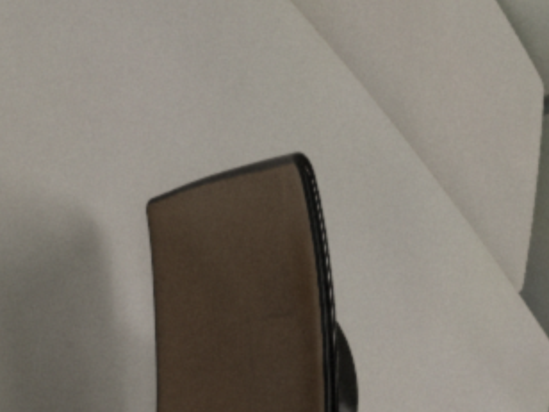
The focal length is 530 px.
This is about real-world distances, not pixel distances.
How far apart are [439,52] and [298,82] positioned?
1.137 ft

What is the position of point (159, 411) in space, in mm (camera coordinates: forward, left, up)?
(335, 79, -139)

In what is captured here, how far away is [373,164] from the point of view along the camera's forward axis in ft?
1.949

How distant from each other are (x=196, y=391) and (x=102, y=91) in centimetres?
23.4

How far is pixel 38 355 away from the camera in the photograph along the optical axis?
321 mm

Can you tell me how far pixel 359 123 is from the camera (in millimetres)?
591

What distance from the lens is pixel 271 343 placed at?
0.268 metres

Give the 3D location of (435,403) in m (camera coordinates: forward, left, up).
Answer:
(0.596, -0.197, -0.243)

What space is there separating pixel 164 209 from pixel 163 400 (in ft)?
0.423

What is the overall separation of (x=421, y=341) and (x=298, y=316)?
1.361 feet

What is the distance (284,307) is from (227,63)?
0.976 ft

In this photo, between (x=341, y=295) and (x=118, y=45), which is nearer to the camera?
(x=118, y=45)

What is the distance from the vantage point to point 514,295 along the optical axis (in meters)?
0.787

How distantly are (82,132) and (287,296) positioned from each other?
0.730ft

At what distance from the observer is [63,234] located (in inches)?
13.80

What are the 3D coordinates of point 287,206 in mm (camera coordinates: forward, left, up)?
(192, -5, 0)

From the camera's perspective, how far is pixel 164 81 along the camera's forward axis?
430 mm

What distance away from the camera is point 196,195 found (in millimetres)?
282

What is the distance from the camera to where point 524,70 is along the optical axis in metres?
1.045
